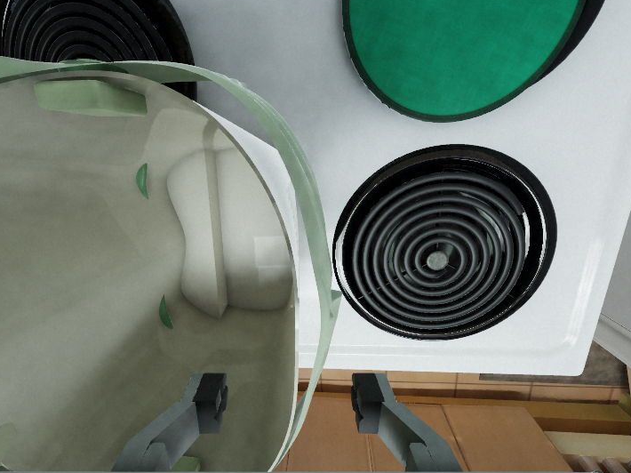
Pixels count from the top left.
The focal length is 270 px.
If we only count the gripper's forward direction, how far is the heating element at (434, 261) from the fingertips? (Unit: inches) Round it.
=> About 7 in.
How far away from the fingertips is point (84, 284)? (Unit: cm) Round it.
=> About 18 cm.
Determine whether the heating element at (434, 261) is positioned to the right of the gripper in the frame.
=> Yes.
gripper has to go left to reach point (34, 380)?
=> Yes.
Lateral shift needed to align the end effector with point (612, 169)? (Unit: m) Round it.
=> 0.32 m to the right.
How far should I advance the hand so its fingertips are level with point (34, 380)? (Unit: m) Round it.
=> About 0.04 m.
